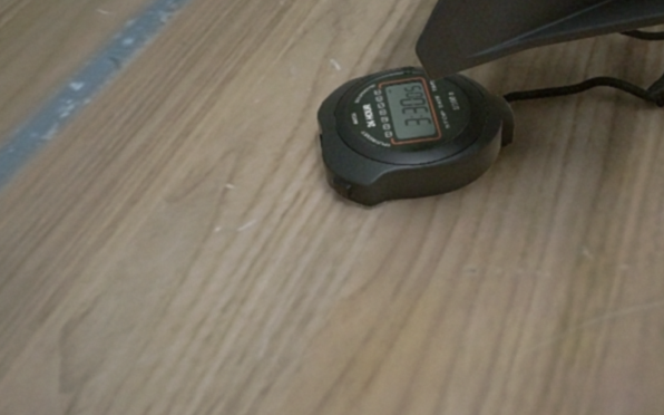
Operator: Depth to pixel [145, 59], please.
a: 24cm
b: 16cm
c: 38cm
Robot: c
Operator: Need depth of pixel [169, 230] from the camera.
a: 30cm
b: 62cm
c: 7cm
d: 14cm
Robot: a
Operator: Seen from the camera, which is farther off, pixel [300, 356] or the black stopwatch near [457, 129]?
a: pixel [300, 356]
b: the black stopwatch near [457, 129]
Robot: b
Operator: So how far away from us is pixel [238, 322] in this picture?
a: 18cm
b: 12cm
c: 8cm
d: 26cm
Robot: d
